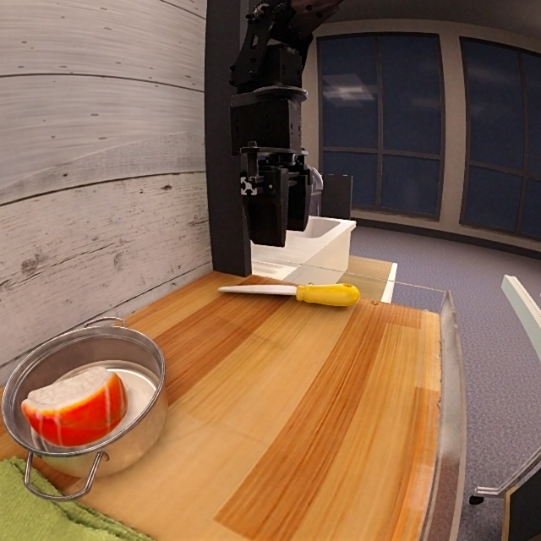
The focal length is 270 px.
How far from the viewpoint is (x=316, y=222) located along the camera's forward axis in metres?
0.612

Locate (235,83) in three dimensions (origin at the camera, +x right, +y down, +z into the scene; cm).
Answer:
(-2.6, -13.9, 16.8)

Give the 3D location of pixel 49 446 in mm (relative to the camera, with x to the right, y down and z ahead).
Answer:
(-116, 93, 88)

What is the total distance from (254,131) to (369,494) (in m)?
0.220

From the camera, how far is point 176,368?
16.3 centimetres

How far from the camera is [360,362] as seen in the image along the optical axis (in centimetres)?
16.8

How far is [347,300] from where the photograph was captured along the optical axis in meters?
0.224

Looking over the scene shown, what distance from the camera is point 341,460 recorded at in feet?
0.335

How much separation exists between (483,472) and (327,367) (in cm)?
83.1

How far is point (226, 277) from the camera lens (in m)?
0.302

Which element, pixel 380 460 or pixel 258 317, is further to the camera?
pixel 258 317

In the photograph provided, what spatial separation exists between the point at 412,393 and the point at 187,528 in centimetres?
13.8

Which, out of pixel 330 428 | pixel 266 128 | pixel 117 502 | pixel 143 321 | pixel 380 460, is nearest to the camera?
pixel 117 502

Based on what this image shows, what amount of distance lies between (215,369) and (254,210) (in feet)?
0.353

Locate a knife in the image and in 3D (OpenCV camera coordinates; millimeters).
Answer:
[339,292], at (58, 19, 226)

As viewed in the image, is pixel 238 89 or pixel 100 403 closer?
pixel 100 403

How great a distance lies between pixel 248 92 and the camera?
171 millimetres

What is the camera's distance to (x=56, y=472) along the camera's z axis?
7.7cm
